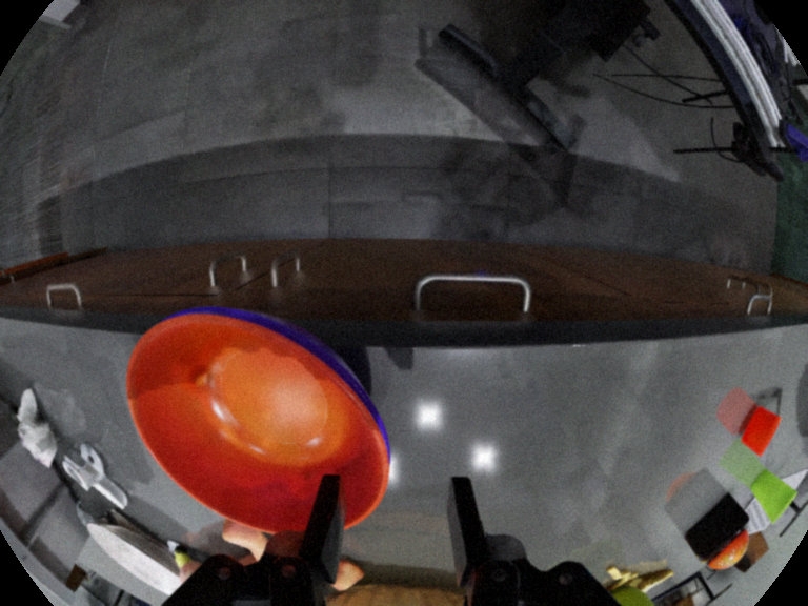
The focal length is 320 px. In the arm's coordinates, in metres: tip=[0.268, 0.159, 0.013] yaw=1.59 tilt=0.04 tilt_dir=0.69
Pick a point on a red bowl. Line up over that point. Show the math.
Red bowl: pixel (266, 403)
Spot straight below the gripper: (396, 393)
Gap right in the image ~ -0.076 m
Gap up in the image ~ -0.007 m
Image right, in the arm's axes = (cos(yaw), sin(yaw)) = (cos(1.59), sin(1.59)) = (-0.019, 1.000)
Image up, in the arm's axes = (-sin(yaw), cos(yaw)) = (-1.000, -0.019)
Move = gap right * image right + gap up * image up = -0.076 * (-0.019, 1.000) + (-0.007) * (-1.000, -0.019) = (0.008, -0.076) m
New position = tip + move = (0.268, 0.159) + (0.008, -0.076) = (0.276, 0.083) m
Length of the move = sqrt(0.008**2 + (-0.076)**2) = 0.076 m
Lined up before moving (within 0.02 m)? 0.076 >= 0.02, so no
